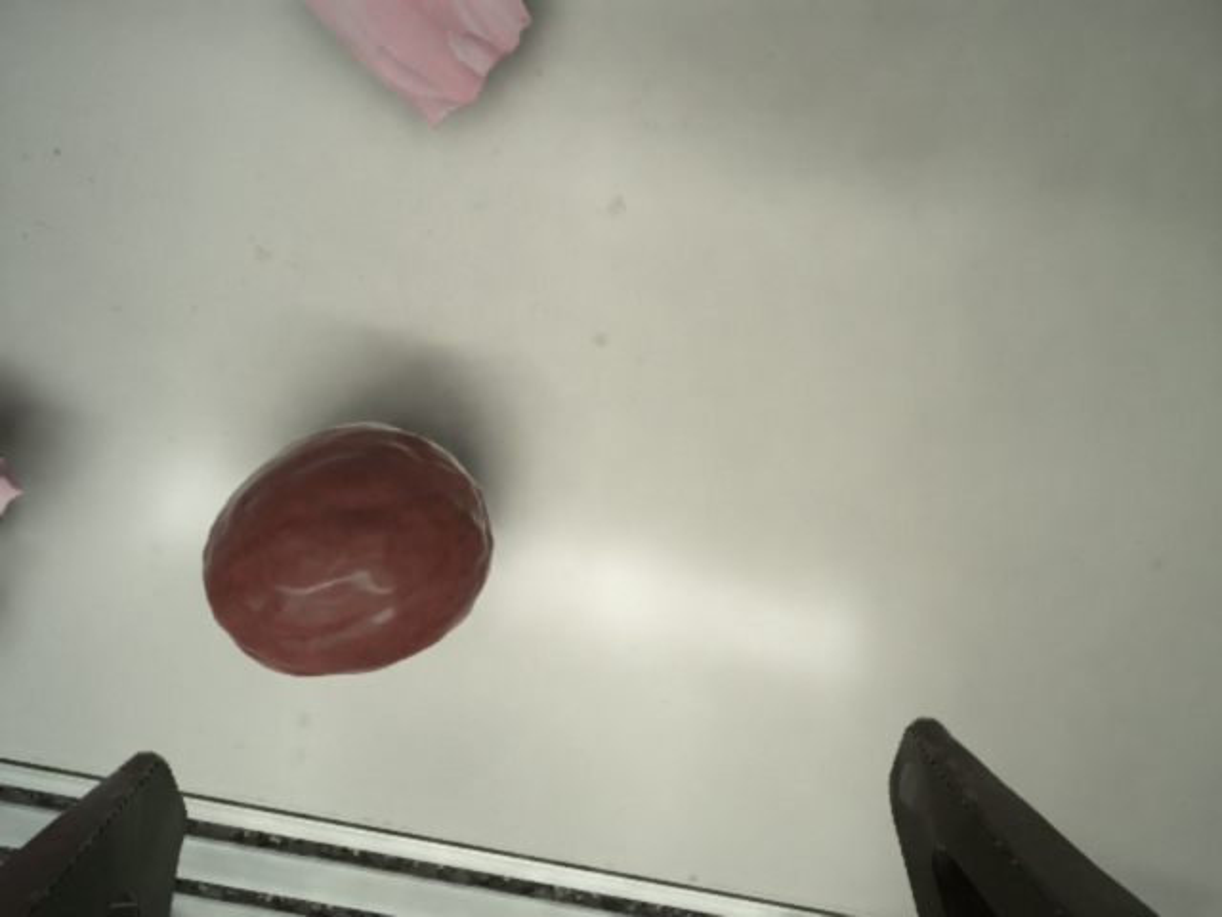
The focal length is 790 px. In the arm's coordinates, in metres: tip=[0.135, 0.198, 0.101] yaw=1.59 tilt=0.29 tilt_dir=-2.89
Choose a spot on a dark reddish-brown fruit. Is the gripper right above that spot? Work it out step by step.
Dark reddish-brown fruit: at (312, 530)
Where the gripper would land: (591, 429)
Error right in the image ≈ -0.070 m
Error up in the image ≈ -0.012 m
Image right, in the arm's axes = (cos(yaw), sin(yaw)) = (cos(1.59), sin(1.59)) = (-0.019, 1.000)
Image up, in the arm's axes = (-sin(yaw), cos(yaw)) = (-1.000, -0.019)
Move = error right * image right + error up * image up = -0.070 * (-0.019, 1.000) + (-0.012) * (-1.000, -0.019) = (0.013, -0.070) m
Goal = tip + move = (0.135, 0.198) + (0.013, -0.070) = (0.148, 0.128) m
Distance to move = sqrt(0.013^2 + (-0.070)^2) = 0.071 m
Lined up (within 0.02 m)? 0.071 >= 0.02, so no
